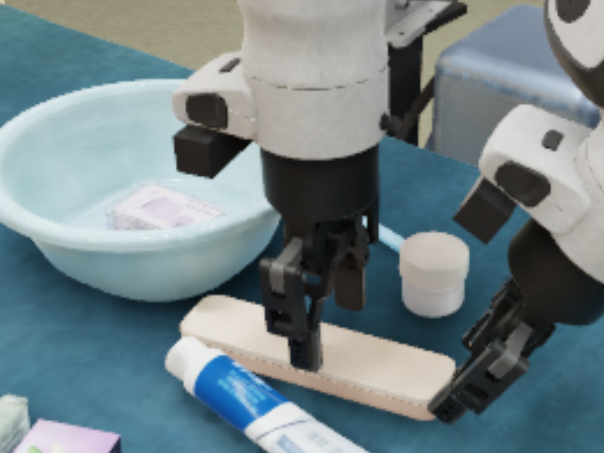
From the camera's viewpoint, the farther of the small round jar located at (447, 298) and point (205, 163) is the small round jar located at (447, 298).
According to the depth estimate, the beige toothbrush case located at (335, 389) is 75.7 cm from the camera.
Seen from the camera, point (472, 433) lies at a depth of 72.7 cm.
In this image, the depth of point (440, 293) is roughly 82.2 cm.
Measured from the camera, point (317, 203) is 67.1 cm away.
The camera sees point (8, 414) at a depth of 72.3 cm.
